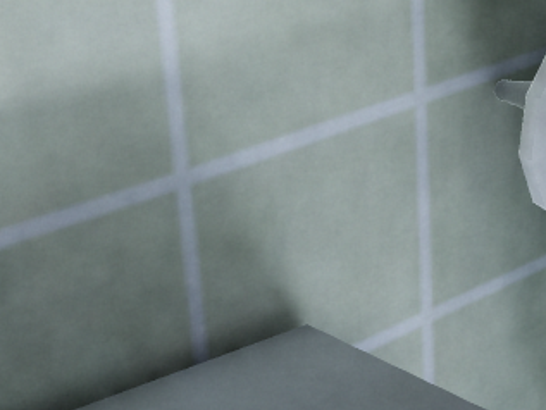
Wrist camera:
**Camera-to-spot at pixel (x=130, y=345) range? No need to be exact. Don't use digits.**
eighteen centimetres

**Camera-to-spot at pixel (x=61, y=228) range? No need to be exact. Don't use digits.**
seventeen centimetres

**Camera-to-spot at pixel (x=121, y=295) range? No need to be exact. Don't use digits.**
eighteen centimetres

**Camera-to-spot at pixel (x=428, y=145) range? No need to be exact. Don't use digits.**
twenty-one centimetres

